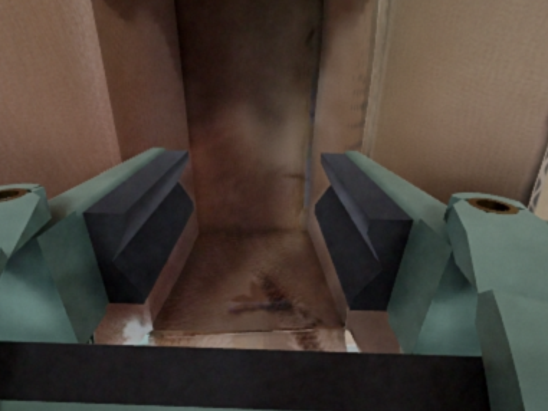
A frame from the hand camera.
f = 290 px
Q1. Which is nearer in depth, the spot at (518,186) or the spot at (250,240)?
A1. Looks like the spot at (518,186).

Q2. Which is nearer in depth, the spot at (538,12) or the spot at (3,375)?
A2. The spot at (3,375), I think.

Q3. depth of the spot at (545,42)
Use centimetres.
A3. Approximately 7.4 centimetres.

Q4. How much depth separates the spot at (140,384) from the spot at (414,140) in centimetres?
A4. Approximately 8.6 centimetres.

